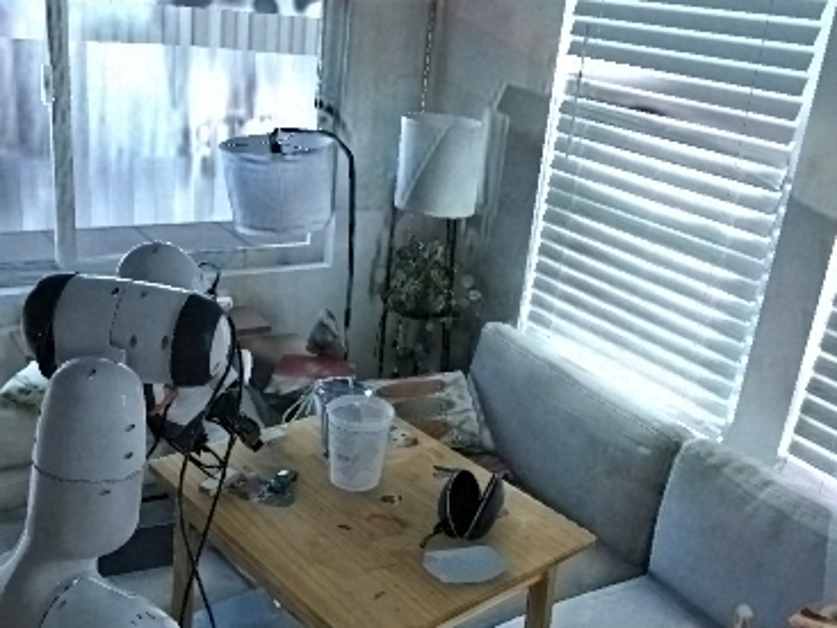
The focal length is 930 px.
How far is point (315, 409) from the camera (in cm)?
273.5
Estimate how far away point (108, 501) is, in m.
0.940
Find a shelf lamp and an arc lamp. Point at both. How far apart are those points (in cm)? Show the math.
Shelf lamp: at (432, 160), depth ≈ 283.8 cm
Arc lamp: at (290, 183), depth ≈ 277.6 cm
Gap across the image ≈ 42.9 cm
Depth gap = 283.8 − 277.6 = 6.2 cm
Straight-line distance = √(gap across the image² + depth gap²) = √(42.9² + 6.2²) = 43.3 cm
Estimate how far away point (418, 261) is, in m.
2.980
